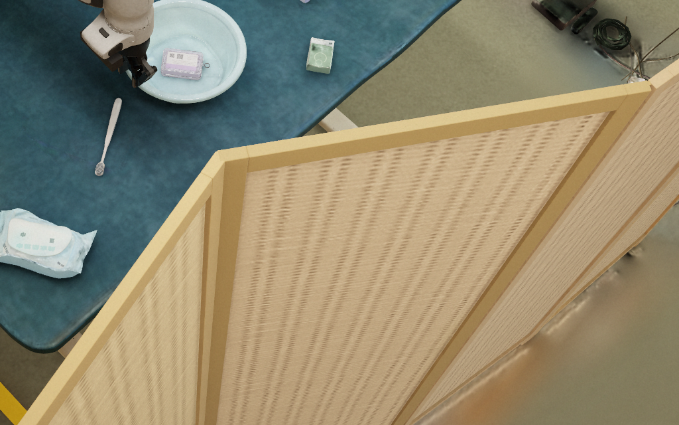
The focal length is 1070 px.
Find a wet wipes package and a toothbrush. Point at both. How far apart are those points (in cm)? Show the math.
Wet wipes package: pixel (40, 250), depth: about 201.9 cm
Toothbrush: pixel (118, 102), depth: about 223.7 cm
Difference in the image plane: about 32.0 cm
Depth difference = 223.7 - 201.9 = 21.8 cm
Straight-line distance = sqrt(difference in the image plane^2 + depth difference^2) = sqrt(32.0^2 + 21.8^2) = 38.7 cm
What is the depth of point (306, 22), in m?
2.407
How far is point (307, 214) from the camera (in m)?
1.342
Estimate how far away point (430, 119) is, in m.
1.204
